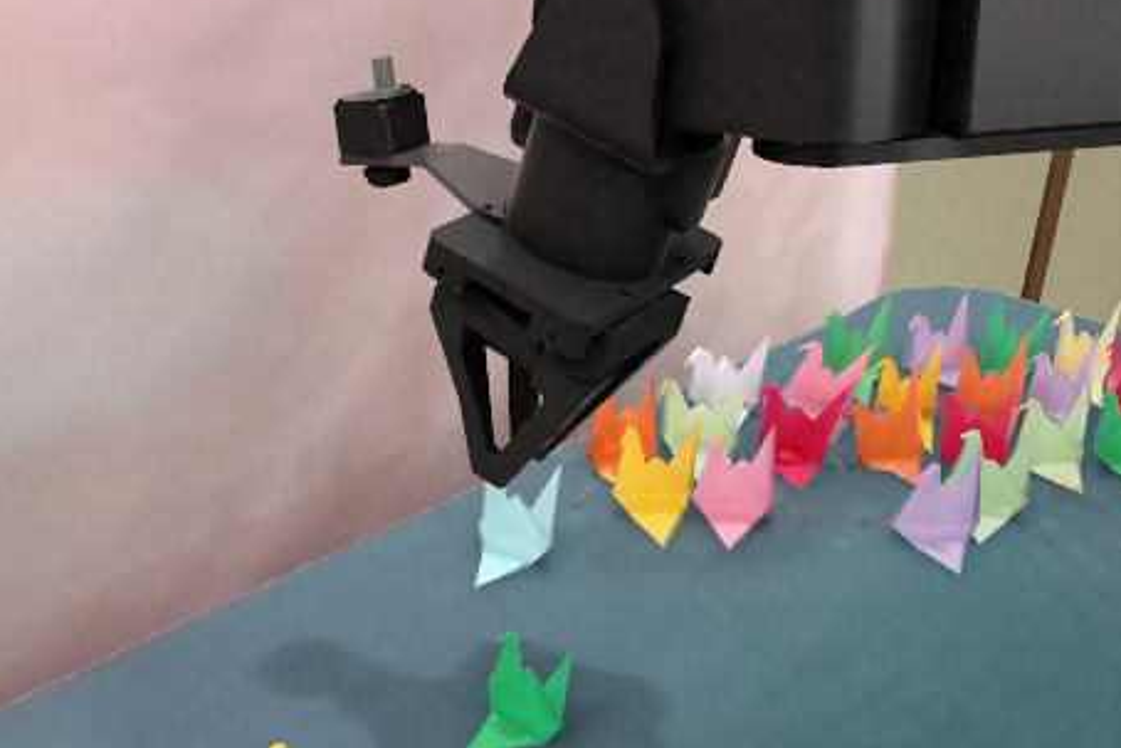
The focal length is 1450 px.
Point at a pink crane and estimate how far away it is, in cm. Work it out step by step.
Location: (741, 482)
Endpoints: (696, 486), (775, 486)
Apparent size = 775 - 696 = 79 px
True size: about 3.6 cm
Distance from the camera = focal length * true size / apparent size = 1450 * 3.6 / 79 = 66.1 cm
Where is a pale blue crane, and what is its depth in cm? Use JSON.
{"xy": [524, 527], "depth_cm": 63.8}
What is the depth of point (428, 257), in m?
0.47
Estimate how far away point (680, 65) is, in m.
0.42
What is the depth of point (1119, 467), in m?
0.73
